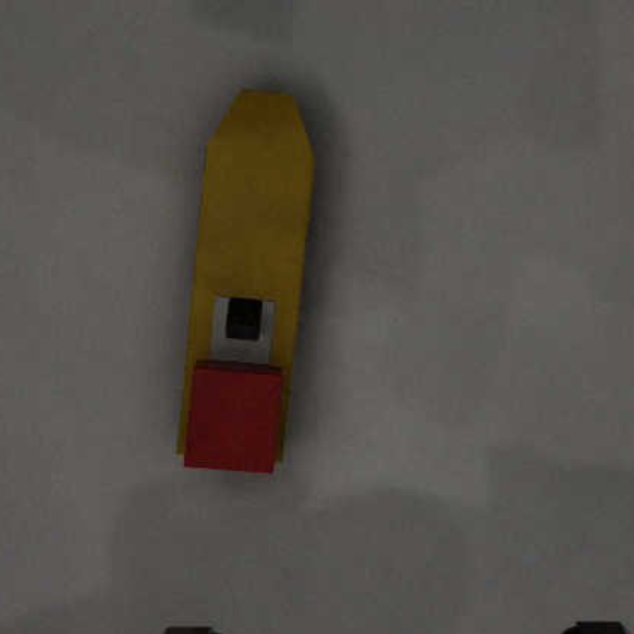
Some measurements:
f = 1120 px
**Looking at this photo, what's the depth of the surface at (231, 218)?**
Around 17 cm.

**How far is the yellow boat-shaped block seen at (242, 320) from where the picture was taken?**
16 cm from the camera.

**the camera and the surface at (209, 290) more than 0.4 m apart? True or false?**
false

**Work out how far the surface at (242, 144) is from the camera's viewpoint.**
I'd estimate 17 cm.

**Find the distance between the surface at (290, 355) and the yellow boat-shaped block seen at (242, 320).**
That's roughly 1 cm.

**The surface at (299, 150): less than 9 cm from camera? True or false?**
false

